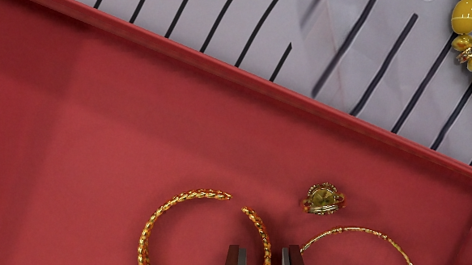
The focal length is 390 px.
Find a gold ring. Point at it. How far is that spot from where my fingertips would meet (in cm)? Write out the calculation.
Where the fingertips would meet: pixel (264, 261), depth ≈ 16.6 cm
Gold ring: pixel (320, 197), depth ≈ 17.1 cm
Ahead = object depth - fingertip depth = 17.1 - 16.6 = 0.5 cm
Right of the fingertips ≈ 2.5 cm
Down from the fingertips ≈ -2.7 cm
Distance = √(ahead² + right² + down²) = √(0.5² + 2.5² + (-2.7)²) = 3.7 cm
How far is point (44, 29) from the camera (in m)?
0.169
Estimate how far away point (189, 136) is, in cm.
17.4
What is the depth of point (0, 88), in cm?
17.3
